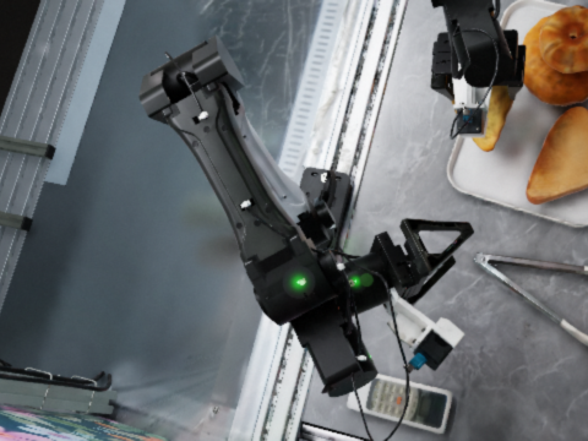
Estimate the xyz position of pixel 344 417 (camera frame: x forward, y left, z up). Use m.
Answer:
(1.161, -0.069, -0.265)

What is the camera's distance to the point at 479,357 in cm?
113.1

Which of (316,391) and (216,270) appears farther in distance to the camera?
(216,270)

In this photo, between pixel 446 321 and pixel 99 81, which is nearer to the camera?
pixel 446 321

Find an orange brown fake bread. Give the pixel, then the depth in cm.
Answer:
(567,141), 114.0 cm

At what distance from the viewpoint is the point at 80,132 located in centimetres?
138.4

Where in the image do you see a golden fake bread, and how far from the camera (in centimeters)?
(577, 52), 112.1 centimeters

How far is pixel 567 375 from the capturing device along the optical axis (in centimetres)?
109.4

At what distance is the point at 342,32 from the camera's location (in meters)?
1.305

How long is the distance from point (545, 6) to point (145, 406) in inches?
31.85

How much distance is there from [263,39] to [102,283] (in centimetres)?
44.7

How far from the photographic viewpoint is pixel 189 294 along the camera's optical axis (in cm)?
126.4

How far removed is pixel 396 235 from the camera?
47.51 inches

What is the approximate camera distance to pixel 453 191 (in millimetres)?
1200

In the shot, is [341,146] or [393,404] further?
[341,146]

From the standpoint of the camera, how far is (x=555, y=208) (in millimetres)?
1150

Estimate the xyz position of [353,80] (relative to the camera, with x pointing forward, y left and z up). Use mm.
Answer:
(1286, -89, 210)

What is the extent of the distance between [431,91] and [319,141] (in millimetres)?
180

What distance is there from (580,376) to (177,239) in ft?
1.974
